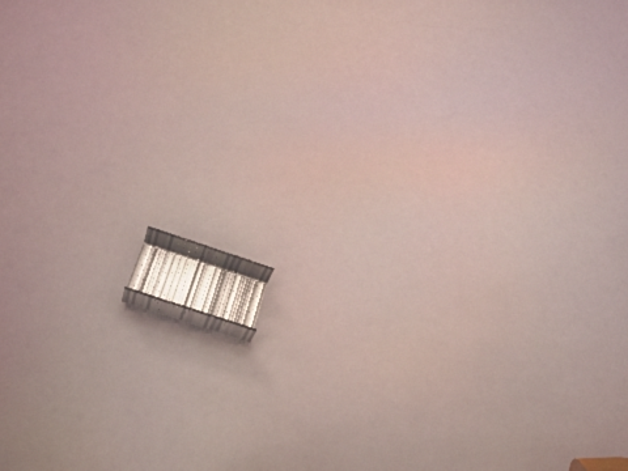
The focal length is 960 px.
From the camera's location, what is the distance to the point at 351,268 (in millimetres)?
184

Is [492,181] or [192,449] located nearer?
[192,449]

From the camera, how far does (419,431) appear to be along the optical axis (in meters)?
0.17

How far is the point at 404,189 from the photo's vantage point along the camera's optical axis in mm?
195

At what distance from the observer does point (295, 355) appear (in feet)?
0.57

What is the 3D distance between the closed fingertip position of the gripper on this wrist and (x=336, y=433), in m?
0.07

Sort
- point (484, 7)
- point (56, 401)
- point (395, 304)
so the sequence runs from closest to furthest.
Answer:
1. point (56, 401)
2. point (395, 304)
3. point (484, 7)

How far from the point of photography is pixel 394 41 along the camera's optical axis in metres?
0.21

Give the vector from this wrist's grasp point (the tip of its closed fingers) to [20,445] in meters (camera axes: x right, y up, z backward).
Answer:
(-0.050, -0.006, -0.058)

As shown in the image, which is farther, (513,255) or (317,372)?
(513,255)

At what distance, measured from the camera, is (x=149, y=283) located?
0.17 m

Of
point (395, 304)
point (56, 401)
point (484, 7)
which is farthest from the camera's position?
point (484, 7)

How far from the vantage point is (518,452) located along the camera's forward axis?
0.18 meters

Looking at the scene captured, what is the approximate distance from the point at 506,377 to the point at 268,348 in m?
0.05

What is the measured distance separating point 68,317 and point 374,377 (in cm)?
5.5

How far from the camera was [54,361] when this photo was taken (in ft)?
0.53

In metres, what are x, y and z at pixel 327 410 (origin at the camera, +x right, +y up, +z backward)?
(0.002, -0.031, -0.170)

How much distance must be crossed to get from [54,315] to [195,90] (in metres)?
0.06

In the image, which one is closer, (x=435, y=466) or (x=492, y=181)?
(x=435, y=466)

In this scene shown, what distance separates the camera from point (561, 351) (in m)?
0.19

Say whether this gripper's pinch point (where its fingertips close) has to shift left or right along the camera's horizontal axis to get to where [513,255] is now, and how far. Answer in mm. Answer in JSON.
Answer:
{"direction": "right", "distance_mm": 37}

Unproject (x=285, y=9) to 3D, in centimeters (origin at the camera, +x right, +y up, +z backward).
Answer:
(-0.6, 4.9, -20.8)

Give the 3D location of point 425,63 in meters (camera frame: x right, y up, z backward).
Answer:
(0.025, 0.038, -0.211)

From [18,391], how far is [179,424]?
2.7 centimetres

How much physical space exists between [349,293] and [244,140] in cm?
3.7

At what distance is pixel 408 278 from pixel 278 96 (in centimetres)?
4.6
